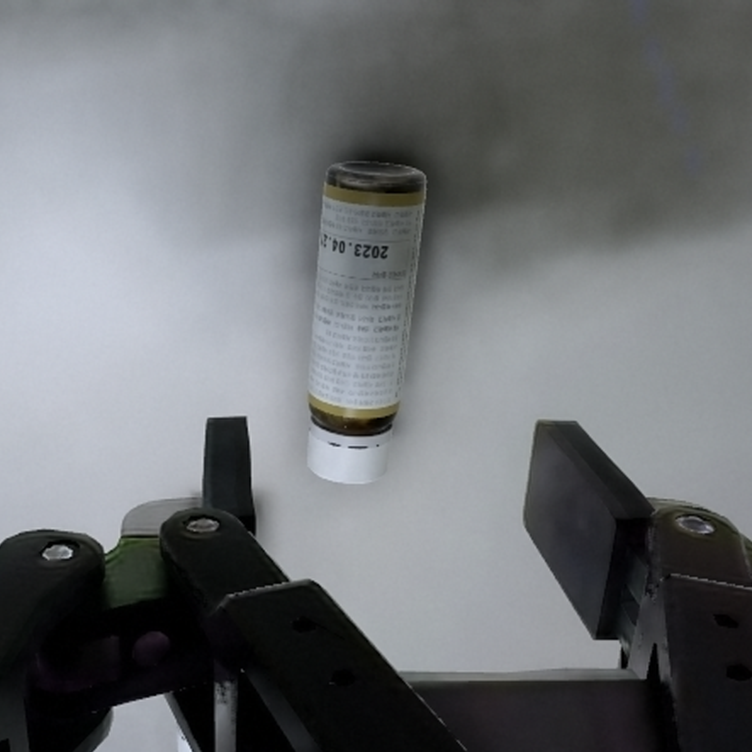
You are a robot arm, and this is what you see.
**Distance of the white bottle located at <369, 304> from the lens?**
Approx. 22.4 cm.

**how long the white bottle located at <369, 304> in real life**
Approx. 7.0 cm.

**Tell me how wide the white bottle located at <369, 304> is.**
Approx. 2.3 cm.

